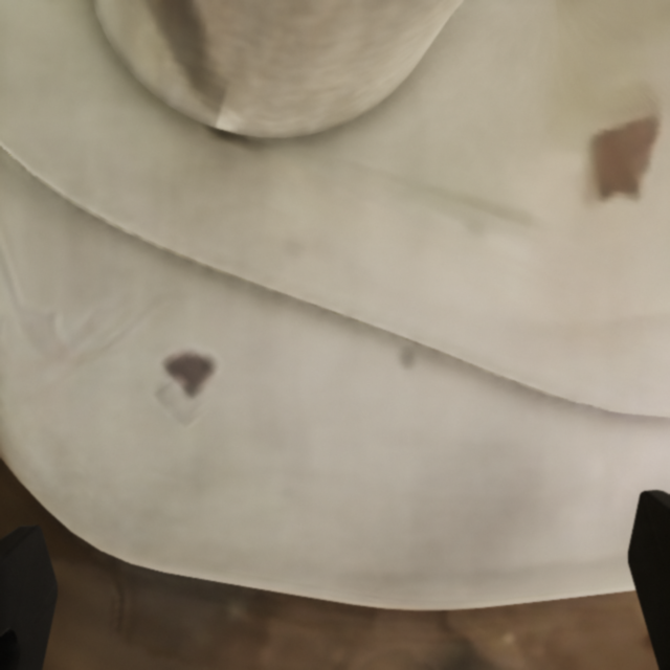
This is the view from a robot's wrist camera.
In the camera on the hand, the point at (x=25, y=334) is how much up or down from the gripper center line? 1.7 centimetres up
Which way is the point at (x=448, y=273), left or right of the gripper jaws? right
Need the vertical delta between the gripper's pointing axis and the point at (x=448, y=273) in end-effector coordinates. 3.0 centimetres up
